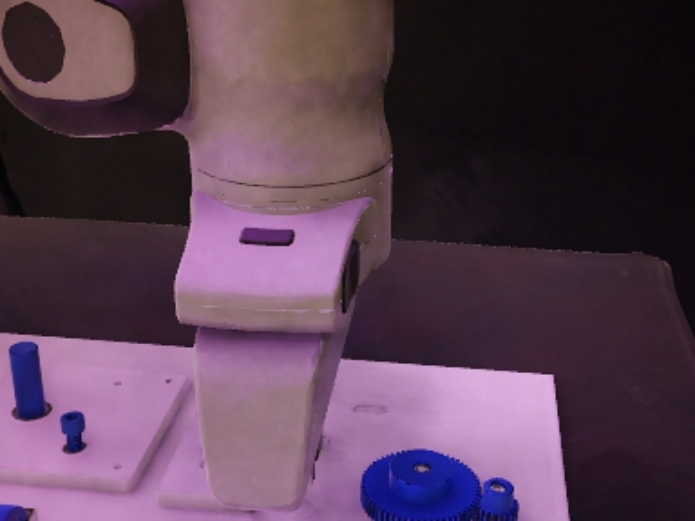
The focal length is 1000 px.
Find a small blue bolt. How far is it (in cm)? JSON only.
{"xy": [76, 424], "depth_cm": 52.8}
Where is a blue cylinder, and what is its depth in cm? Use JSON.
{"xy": [28, 375], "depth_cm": 55.5}
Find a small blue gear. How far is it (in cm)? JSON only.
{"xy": [493, 500], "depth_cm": 49.3}
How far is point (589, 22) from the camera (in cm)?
109.3
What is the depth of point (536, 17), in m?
1.129
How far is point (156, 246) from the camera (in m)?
0.837
